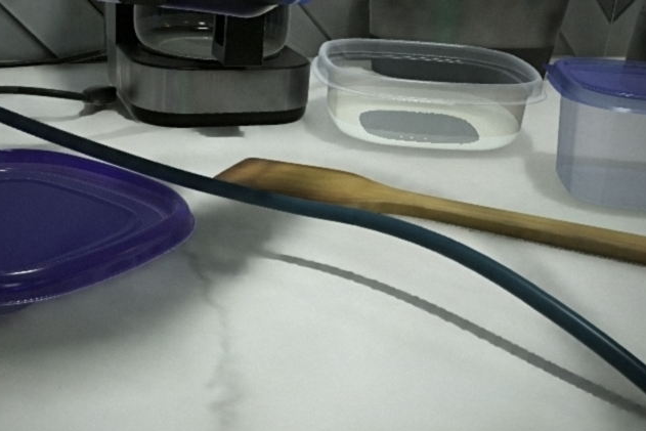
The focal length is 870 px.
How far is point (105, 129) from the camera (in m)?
0.625
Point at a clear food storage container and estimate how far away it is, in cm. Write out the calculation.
Location: (359, 93)
Edge pixels: (327, 87), (533, 103)
Span in the image = sqrt((533 - 327)^2 + (103 - 87)^2) = 207 px
Real span: about 14.3 cm
Distance = focal length * real span / span in the image = 870 * 14.3 / 207 = 60.1 cm
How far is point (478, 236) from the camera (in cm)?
47.7
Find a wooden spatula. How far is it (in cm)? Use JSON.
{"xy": [412, 204], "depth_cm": 49.5}
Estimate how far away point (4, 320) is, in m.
0.357
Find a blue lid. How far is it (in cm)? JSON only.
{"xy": [597, 78], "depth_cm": 56.4}
